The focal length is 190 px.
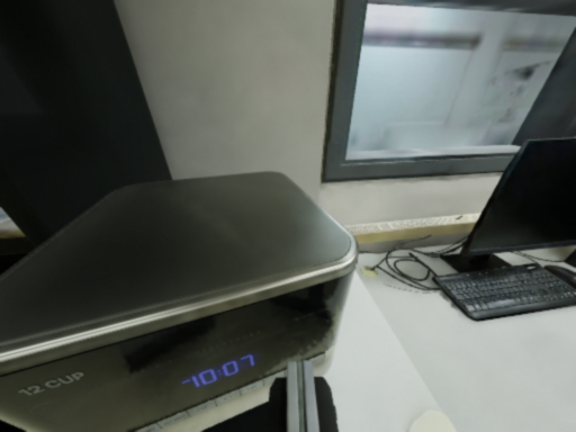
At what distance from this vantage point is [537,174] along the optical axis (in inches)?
17.93

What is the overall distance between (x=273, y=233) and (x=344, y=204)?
0.665 meters

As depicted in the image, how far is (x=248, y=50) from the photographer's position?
394 millimetres

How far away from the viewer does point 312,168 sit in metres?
0.542

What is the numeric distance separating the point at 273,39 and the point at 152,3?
0.226 m

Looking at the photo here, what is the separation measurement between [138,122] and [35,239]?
0.877 ft

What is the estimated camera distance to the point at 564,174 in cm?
46.4

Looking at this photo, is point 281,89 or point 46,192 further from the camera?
point 281,89

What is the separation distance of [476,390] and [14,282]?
0.763 metres

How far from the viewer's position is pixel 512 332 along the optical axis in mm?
543

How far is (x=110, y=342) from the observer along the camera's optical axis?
75mm

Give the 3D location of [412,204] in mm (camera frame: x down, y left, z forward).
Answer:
(-51, -533, 798)

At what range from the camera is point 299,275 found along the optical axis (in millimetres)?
97

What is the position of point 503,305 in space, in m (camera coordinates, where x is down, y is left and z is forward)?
(0.287, -0.692, 0.597)

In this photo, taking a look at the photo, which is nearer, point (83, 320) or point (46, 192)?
point (83, 320)

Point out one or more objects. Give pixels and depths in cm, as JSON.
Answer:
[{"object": "black computer mouse", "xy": [572, 277], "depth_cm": 67.2}, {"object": "black keyboard", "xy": [511, 297], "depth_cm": 61.7}]

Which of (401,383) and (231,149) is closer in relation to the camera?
(401,383)

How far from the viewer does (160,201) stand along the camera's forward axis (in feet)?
0.575
